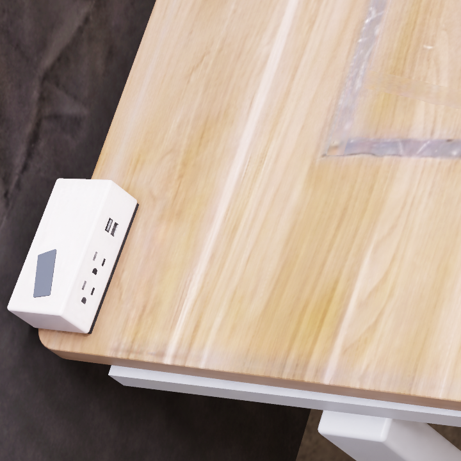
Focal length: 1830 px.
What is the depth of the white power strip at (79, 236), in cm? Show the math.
True size ≈ 14.7 cm
Edge pixels: (46, 328), (101, 179)
Apparent size = sqrt((101 - 46)^2 + (328 - 179)^2) = 159 px
Depth = focal length * true size / apparent size = 1830 * 14.7 / 159 = 169.2 cm
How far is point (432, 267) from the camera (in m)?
1.48
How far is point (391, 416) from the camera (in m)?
1.50
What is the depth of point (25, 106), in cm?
176.0
